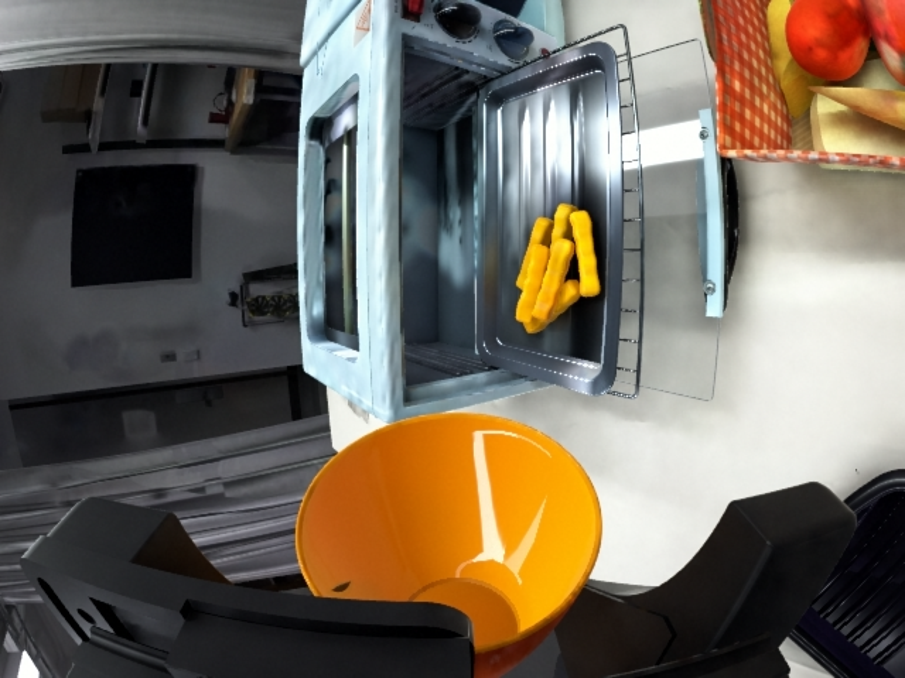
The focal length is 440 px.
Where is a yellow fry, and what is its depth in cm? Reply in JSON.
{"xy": [580, 229], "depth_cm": 25.3}
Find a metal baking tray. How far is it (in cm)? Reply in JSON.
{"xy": [574, 137], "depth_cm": 25.7}
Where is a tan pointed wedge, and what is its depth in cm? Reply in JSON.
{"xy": [880, 109], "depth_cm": 12.0}
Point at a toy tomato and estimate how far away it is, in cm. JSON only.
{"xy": [812, 37], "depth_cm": 13.5}
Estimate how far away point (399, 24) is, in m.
0.24
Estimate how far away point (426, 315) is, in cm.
48.3
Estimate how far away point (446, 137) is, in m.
0.45
